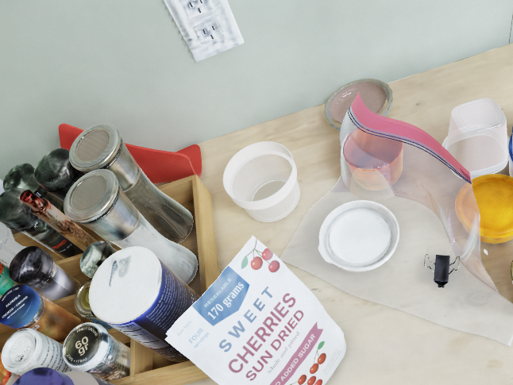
To grasp the frosted round tub, the gripper must open about 8.9 centimeters.
